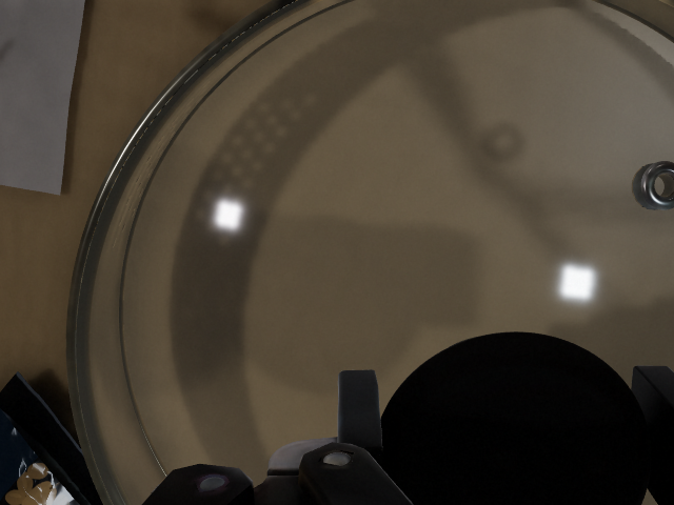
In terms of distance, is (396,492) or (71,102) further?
(71,102)

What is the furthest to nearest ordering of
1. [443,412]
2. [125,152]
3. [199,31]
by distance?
[199,31], [125,152], [443,412]

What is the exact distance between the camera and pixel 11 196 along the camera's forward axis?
23.7 cm

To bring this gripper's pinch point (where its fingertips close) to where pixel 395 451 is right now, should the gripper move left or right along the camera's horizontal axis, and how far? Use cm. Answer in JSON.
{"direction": "left", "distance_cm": 2.3}

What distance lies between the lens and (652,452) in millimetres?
151

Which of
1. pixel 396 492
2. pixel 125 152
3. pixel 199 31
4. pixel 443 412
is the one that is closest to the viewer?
pixel 396 492

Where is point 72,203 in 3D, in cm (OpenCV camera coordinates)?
(-7.9, -1.5, 23.7)

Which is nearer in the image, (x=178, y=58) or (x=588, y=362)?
(x=588, y=362)

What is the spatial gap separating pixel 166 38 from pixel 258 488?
0.478 feet

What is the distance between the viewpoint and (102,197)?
18.8 cm

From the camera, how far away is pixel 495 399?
14.5cm

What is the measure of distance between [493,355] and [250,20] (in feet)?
0.301

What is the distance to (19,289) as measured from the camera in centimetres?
24.4

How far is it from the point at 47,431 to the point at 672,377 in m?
0.186

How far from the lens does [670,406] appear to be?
142 mm

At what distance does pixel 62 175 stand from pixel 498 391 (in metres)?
0.149

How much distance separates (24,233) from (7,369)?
0.149 ft

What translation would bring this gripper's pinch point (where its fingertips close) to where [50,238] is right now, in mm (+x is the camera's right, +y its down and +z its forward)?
(-121, -37, 71)

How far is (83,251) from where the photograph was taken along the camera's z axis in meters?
0.191

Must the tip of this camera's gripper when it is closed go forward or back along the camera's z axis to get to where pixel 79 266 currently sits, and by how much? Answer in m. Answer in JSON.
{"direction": "forward", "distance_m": 0.023}

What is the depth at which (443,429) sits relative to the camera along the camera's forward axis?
146 mm

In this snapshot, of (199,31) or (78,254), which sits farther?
(199,31)

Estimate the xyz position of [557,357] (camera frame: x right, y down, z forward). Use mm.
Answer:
(41, 19, 145)

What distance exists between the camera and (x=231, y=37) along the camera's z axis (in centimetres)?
17.8

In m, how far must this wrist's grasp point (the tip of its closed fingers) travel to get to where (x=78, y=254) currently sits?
0.105

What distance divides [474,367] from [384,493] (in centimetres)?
4.2

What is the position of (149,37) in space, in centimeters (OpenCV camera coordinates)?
(-5.3, -6.1, 22.5)
